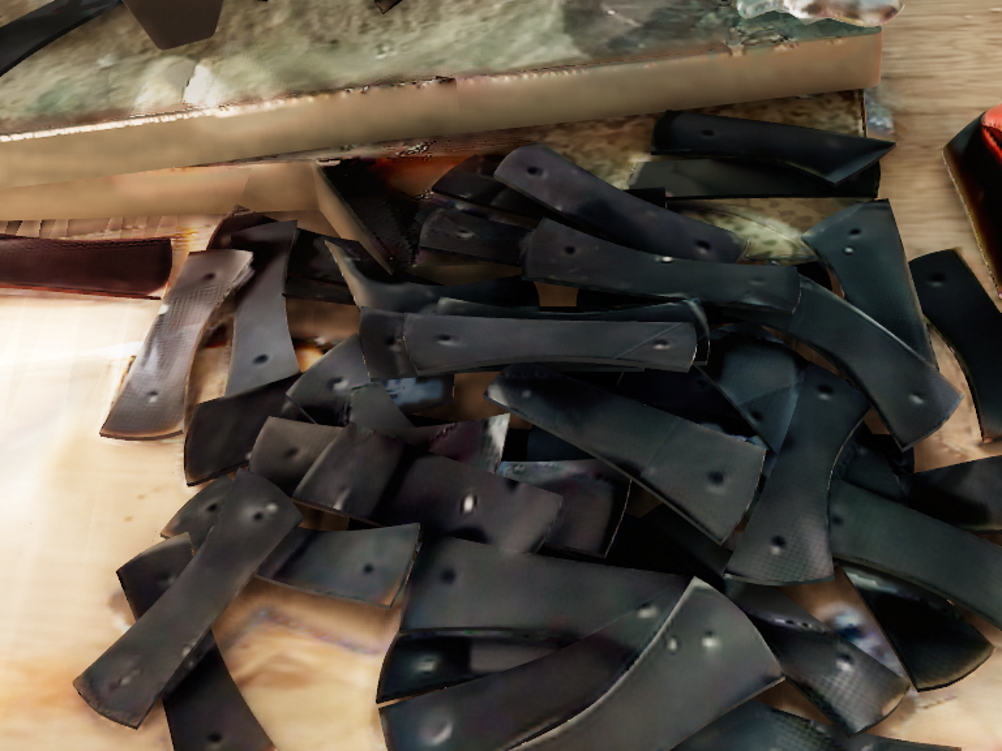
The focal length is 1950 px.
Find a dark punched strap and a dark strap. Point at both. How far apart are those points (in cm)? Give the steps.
Dark punched strap: at (129, 670), depth ≈ 40.2 cm
Dark strap: at (662, 278), depth ≈ 44.5 cm
Offset in the image plane ≈ 14.1 cm
Depth offset = 44.5 - 40.2 = 4.3 cm
Distance = √(offset in the image plane² + depth offset²) = √(14.1² + 4.3²) = 14.7 cm
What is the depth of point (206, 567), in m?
0.41
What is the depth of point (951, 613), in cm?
39.5
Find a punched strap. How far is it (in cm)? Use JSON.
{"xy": [154, 412], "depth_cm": 45.6}
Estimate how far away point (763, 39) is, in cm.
48.8
